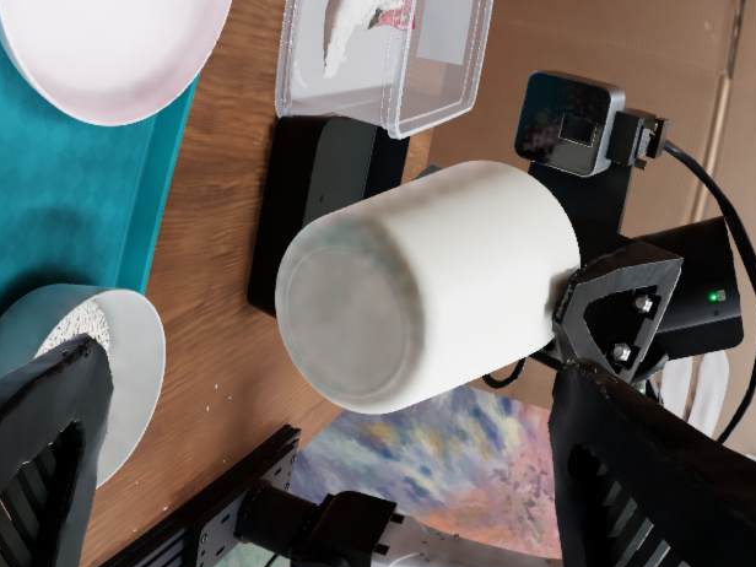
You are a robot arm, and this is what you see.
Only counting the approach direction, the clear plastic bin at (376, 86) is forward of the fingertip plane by 39.6 centimetres.
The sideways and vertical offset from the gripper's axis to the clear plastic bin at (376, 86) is 2.3 centimetres to the right and 7.9 centimetres down.
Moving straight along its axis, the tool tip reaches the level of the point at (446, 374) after 5.1 centimetres.
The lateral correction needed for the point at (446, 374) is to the right.
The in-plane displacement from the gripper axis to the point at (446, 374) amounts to 2.9 centimetres to the right and 4.6 centimetres down.
